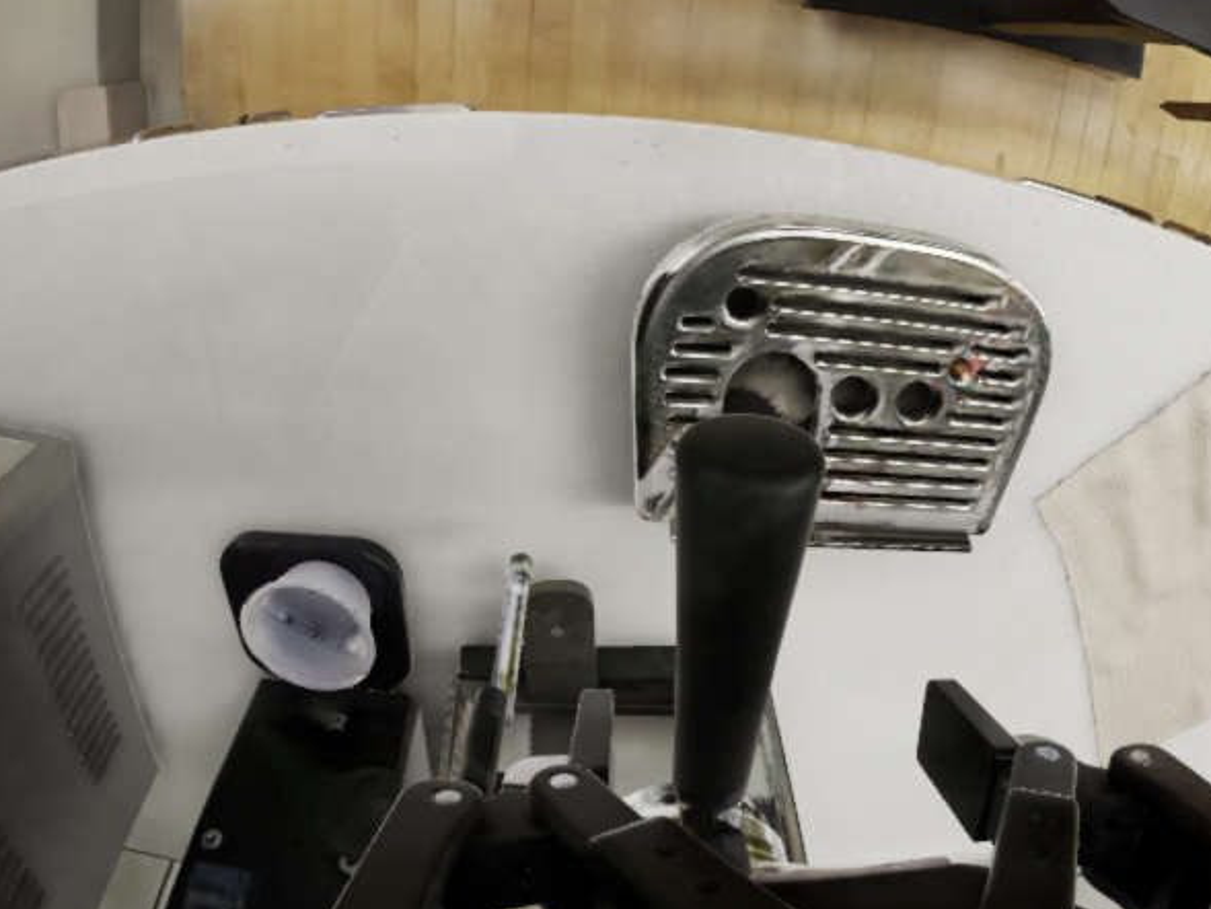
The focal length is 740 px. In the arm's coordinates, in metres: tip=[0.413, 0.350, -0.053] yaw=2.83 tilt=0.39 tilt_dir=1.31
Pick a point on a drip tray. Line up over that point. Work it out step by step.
Drip tray: at (640, 358)
Going straight down, the gripper lands at: (762, 687)
Offset right in the image ~ -0.024 m
Offset up in the image ~ 0.025 m
Image right, in the arm's axes = (cos(yaw), sin(yaw)) = (cos(2.83), sin(2.83)) = (-0.952, 0.307)
Image up, in the arm's axes = (-sin(yaw), cos(yaw)) = (-0.307, -0.952)
Move = offset right * image right + offset up * image up = -0.024 * (-0.952, 0.307) + 0.025 * (-0.307, -0.952) = (0.015, -0.031) m
Target = tip + move = (0.413, 0.350) + (0.015, -0.031) = (0.428, 0.319) m
Distance to move = sqrt(0.015**2 + (-0.031)**2) = 0.034 m
Lined up before the move (within 0.02 m)? 0.034 >= 0.02, so no
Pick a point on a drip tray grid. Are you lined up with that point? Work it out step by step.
Drip tray grid: at (860, 511)
Going straight down, the gripper lands at: (762, 687)
Offset right in the image ~ 0.078 m
Offset up in the image ~ -0.049 m (measured parallel to the ground, though from here the point appears above the landing spot)
Image right, in the arm's axes = (cos(yaw), sin(yaw)) = (cos(2.83), sin(2.83)) = (-0.952, 0.307)
Image up, in the arm's axes = (-sin(yaw), cos(yaw)) = (-0.307, -0.952)
Move = offset right * image right + offset up * image up = 0.078 * (-0.952, 0.307) + (-0.049) * (-0.307, -0.952) = (-0.059, 0.071) m
Target = tip + move = (0.413, 0.350) + (-0.059, 0.071) = (0.354, 0.421) m
Distance to move = sqrt((-0.059)**2 + 0.071**2) = 0.092 m
Lined up (within 0.02 m)? 0.092 >= 0.02, so no
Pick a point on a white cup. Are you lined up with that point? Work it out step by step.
White cup: at (325, 655)
Going straight down, the gripper lands at: (762, 687)
Offset right in the image ~ -0.202 m
Offset up in the image ~ -0.146 m (measured parallel to the ground, though from here the point appears above the landing spot)
Image right, in the arm's axes = (cos(yaw), sin(yaw)) = (cos(2.83), sin(2.83)) = (-0.952, 0.307)
Image up, in the arm's axes = (-sin(yaw), cos(yaw)) = (-0.307, -0.952)
Move = offset right * image right + offset up * image up = -0.202 * (-0.952, 0.307) + (-0.146) * (-0.307, -0.952) = (0.237, 0.077) m
Target = tip + move = (0.413, 0.350) + (0.237, 0.077) = (0.650, 0.427) m
Distance to move = sqrt(0.237**2 + 0.077**2) = 0.249 m
Lined up (within 0.02 m)? 0.249 >= 0.02, so no
